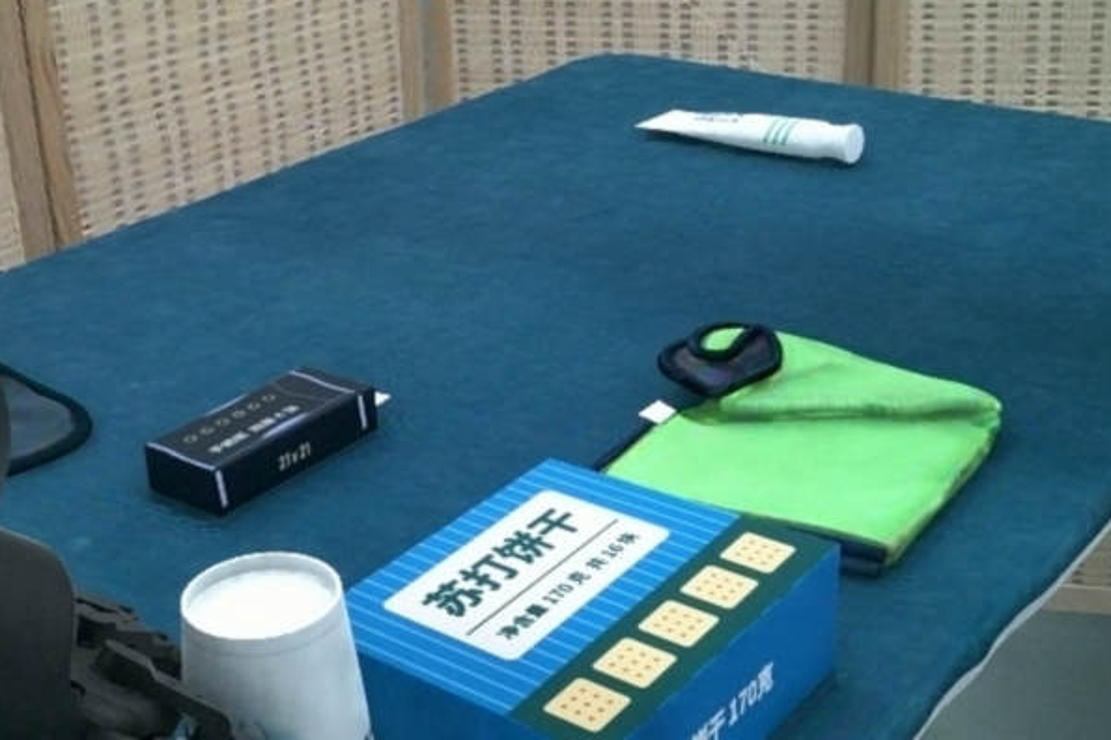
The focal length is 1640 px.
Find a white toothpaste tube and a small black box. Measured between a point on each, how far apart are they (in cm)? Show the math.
White toothpaste tube: pixel (717, 129), depth: about 128.8 cm
Small black box: pixel (253, 436), depth: about 81.3 cm
Difference across the image: about 37.1 cm
Depth difference = 128.8 - 81.3 = 47.5 cm
Distance = sqrt(difference across the image^2 + depth difference^2) = sqrt(37.1^2 + 47.5^2) = 60.3 cm
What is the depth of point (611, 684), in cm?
55.5
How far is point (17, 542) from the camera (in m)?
0.47
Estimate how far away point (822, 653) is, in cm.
64.1
